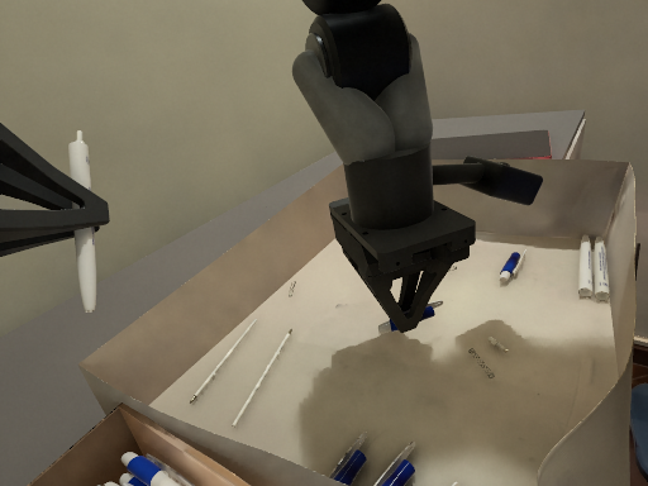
How far away does the white pen barrel located at (84, 253) sit from the point where this was shot? Use centimetres. No need to be exact. 20 centimetres
Distance of the spot at (467, 386) from the lens? Use centimetres. No need to be exact. 27 centimetres
Can you tell how far the finished pen located at (152, 475) is from the camera? Use centimetres. No need to be exact. 21 centimetres
Range to the spot at (481, 419)? Use centimetres. No need to be exact. 25 centimetres
Tell me if the spot at (511, 292) is nearer to the camera than 80 centimetres. Yes or no? yes
